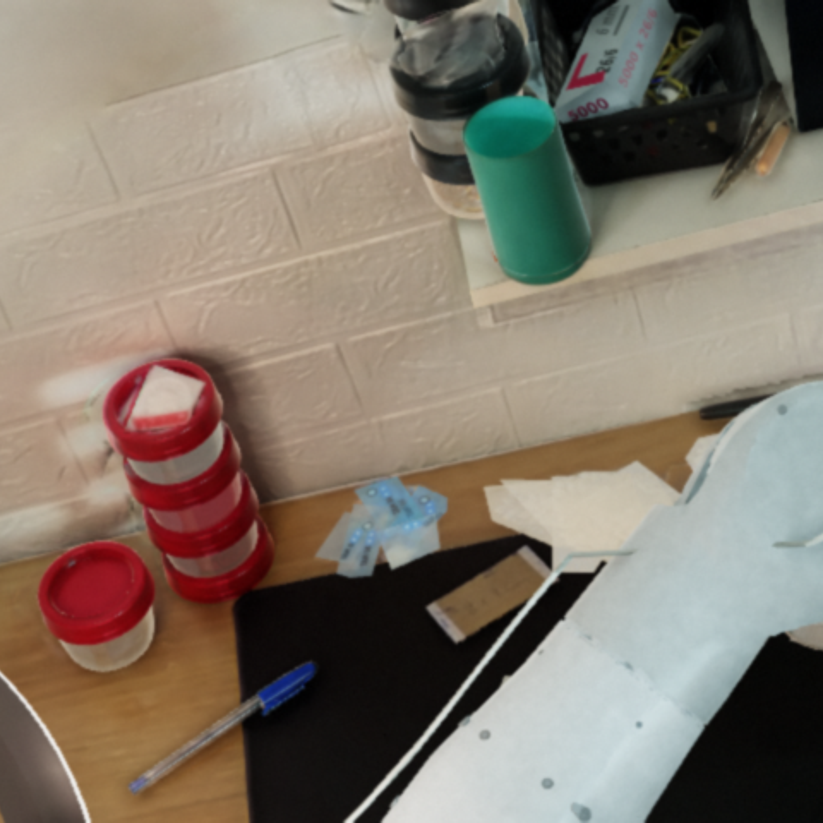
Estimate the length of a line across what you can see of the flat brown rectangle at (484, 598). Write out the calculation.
Actual size ≈ 8.3 cm
Edge pixels: (439, 627), (543, 563)
Apparent size = √((543 - 439)² + (627 - 563)²) = 122 px
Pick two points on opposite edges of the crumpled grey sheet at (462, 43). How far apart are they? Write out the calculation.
Actual size ≈ 5.2 cm
Edge pixels: (403, 52), (498, 38)
Apparent size = √((498 - 403)² + (52 - 38)²) = 96 px
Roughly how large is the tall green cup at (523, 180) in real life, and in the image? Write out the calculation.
Actual size ≈ 10.1 cm
Edge pixels: (500, 98), (551, 274)
Apparent size = √((551 - 500)² + (274 - 98)²) = 183 px
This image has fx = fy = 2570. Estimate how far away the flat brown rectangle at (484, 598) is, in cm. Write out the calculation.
Distance from the camera = focal length × actual size / apparent size = 2570 × 8.3 / 122 = 174.8 cm
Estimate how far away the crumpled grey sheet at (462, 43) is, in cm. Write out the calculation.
Distance from the camera = focal length × actual size / apparent size = 2570 × 5.2 / 96 = 139.2 cm
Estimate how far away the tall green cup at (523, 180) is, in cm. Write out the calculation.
Distance from the camera = focal length × actual size / apparent size = 2570 × 10.1 / 183 = 141.8 cm
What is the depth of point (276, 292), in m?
1.674
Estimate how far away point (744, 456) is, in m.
1.141
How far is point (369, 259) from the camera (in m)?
1.663
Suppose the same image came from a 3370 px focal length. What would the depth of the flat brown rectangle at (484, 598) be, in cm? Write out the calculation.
Distance from the camera = focal length × actual size / apparent size = 3370 × 8.3 / 122 = 229.3 cm
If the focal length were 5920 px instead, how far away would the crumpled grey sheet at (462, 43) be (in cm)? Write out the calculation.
Distance from the camera = focal length × actual size / apparent size = 5920 × 5.2 / 96 = 320.7 cm
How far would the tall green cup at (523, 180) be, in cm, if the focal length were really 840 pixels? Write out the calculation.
Distance from the camera = focal length × actual size / apparent size = 840 × 10.1 / 183 = 46.4 cm
